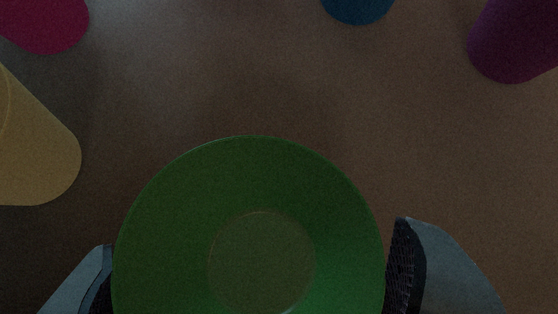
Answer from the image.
The distance between the camera and pixel (76,295) comes out to 9.1 cm.
Pixel (410,311) sits 7.4 cm from the camera.
Pixel (444,286) sits 7.3 cm from the camera.
The scene depth at pixel (388,288) is 9.8 cm.
From pixel (410,311) to pixel (54,304) it is 8.6 cm.
Pixel (438,247) lies at roughly 8.1 cm from the camera.
